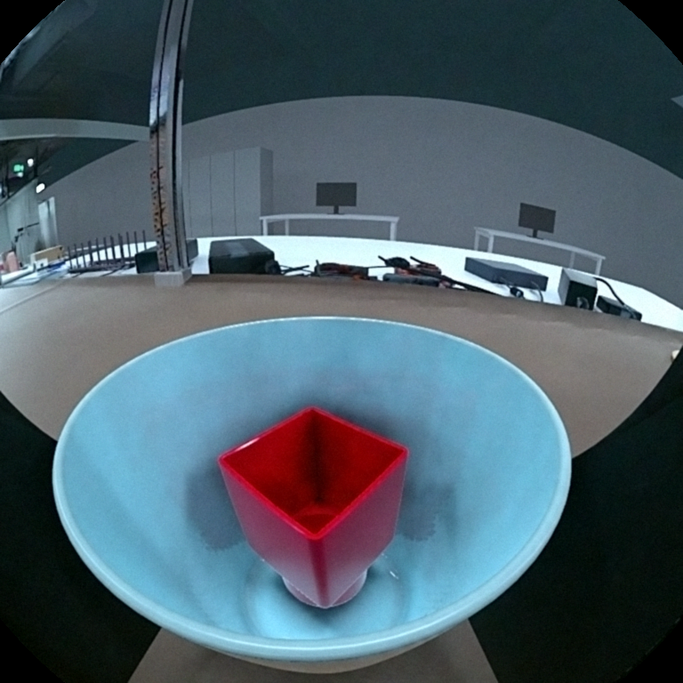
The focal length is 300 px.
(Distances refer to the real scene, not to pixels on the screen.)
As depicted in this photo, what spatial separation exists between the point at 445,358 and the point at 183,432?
0.065m

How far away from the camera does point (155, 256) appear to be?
0.592 meters

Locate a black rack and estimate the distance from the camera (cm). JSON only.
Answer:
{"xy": [101, 268], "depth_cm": 67.6}

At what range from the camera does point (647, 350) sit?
10.15 inches

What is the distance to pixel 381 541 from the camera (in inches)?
2.53

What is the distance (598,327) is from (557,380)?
0.730ft

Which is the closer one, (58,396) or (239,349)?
(239,349)

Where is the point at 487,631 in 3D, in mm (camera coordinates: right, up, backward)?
(30, -60, -37)

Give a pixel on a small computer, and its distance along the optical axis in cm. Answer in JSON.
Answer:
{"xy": [518, 277], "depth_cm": 55.3}

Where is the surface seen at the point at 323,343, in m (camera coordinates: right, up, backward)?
(-0.005, -0.001, -0.082)

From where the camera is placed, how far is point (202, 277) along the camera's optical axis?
0.465 m

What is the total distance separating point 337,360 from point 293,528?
0.158ft

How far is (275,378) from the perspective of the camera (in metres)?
0.082

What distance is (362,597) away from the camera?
2.79 inches

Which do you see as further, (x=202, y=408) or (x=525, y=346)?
(x=525, y=346)

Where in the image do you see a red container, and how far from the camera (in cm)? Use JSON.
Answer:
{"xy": [309, 463], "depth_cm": 8.2}

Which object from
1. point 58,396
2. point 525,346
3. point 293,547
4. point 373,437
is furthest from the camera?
point 525,346

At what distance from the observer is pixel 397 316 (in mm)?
326

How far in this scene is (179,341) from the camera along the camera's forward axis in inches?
2.51

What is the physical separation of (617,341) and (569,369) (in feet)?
0.545
